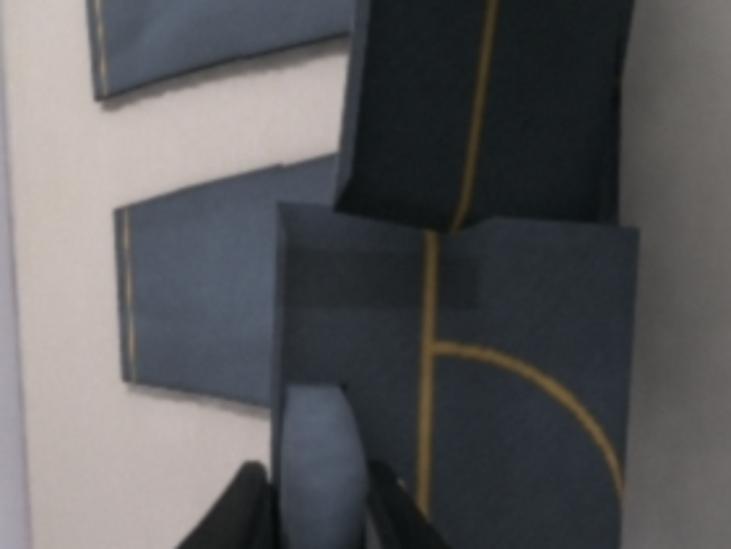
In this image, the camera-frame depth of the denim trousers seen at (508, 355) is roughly 5.2in.
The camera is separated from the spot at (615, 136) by 6.1in.
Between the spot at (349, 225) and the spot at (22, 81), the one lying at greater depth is the spot at (22, 81).
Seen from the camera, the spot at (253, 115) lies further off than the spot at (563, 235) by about 8.5in.
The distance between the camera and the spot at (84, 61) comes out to 18.1in.
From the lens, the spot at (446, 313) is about 5.0in away.
